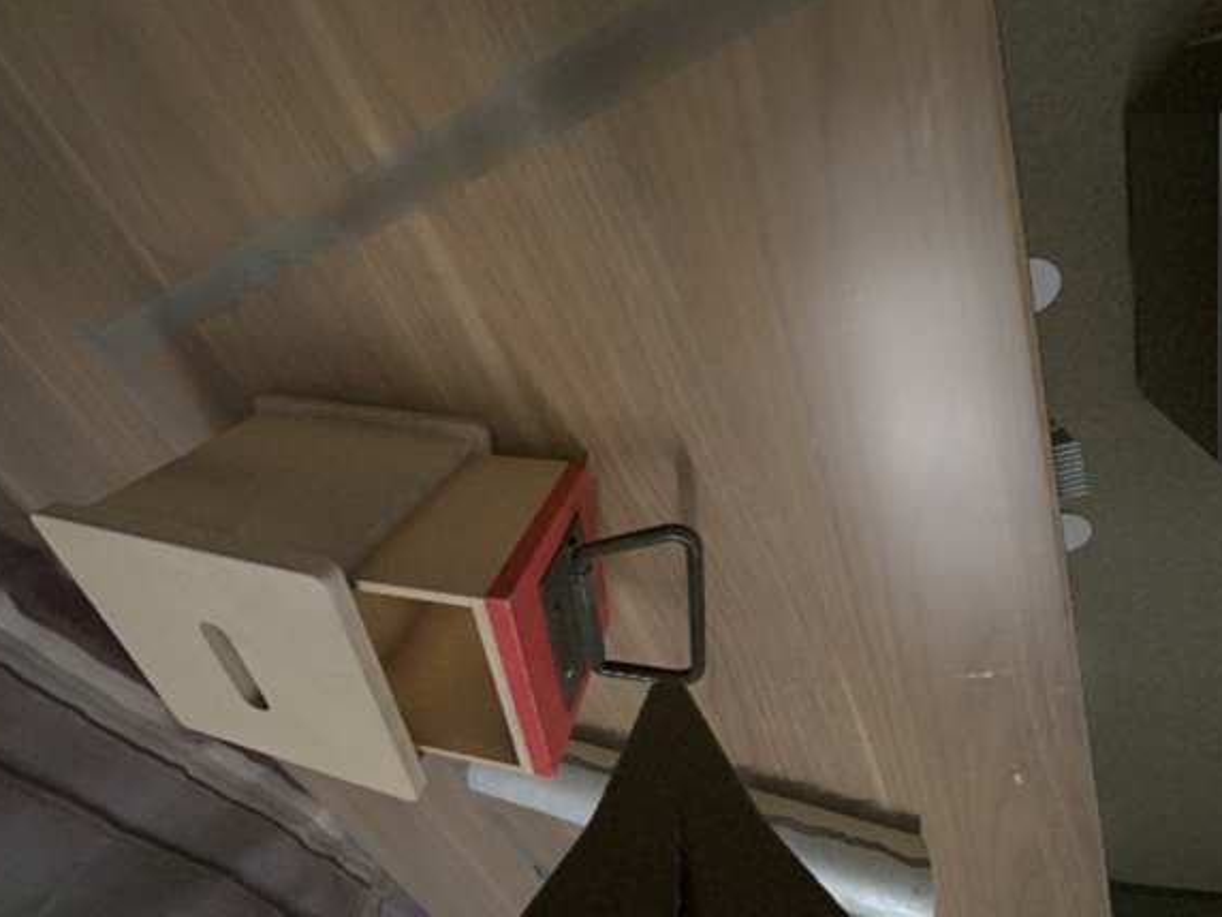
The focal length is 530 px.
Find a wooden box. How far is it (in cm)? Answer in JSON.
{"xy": [238, 605], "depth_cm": 20.9}
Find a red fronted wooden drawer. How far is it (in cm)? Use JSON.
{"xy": [518, 537], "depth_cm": 21.9}
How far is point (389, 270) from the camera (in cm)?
25.0
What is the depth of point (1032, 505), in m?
0.221
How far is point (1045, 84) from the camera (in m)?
0.819
